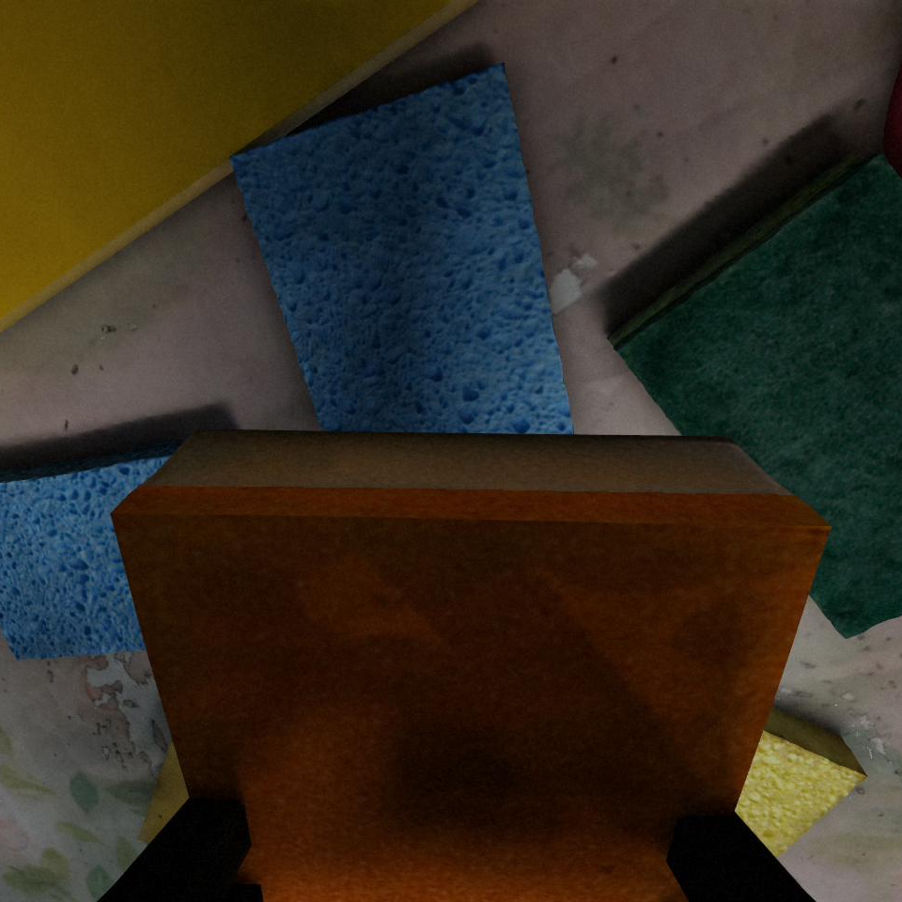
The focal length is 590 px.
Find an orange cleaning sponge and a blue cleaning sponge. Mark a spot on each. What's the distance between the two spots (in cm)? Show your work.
Orange cleaning sponge: at (402, 759), depth ≈ 7.0 cm
Blue cleaning sponge: at (384, 271), depth ≈ 16.2 cm
Difference in the image plane ≈ 8.7 cm
Depth difference = 16.2 − 7.0 = 9.2 cm
Total distance = √(difference in the image plane² + depth difference²) = √(8.7² + 9.2²) = 12.7 cm
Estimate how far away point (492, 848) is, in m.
0.077
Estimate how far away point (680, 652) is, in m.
0.062
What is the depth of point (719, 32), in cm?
14.3
